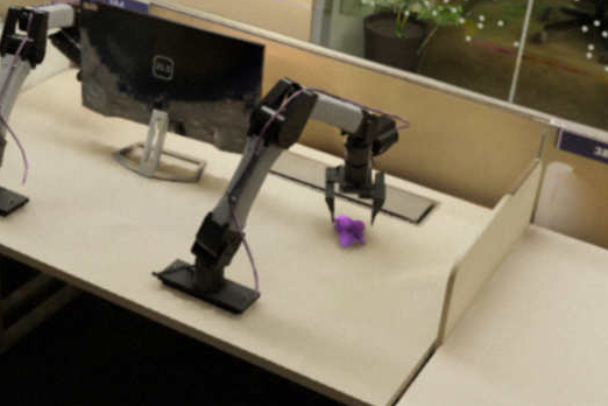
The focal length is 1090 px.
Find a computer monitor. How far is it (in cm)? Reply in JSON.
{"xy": [155, 68], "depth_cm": 259.7}
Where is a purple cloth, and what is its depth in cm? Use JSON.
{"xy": [345, 231], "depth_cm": 250.3}
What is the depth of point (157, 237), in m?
2.443
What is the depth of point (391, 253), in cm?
246.8
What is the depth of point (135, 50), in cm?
260.2
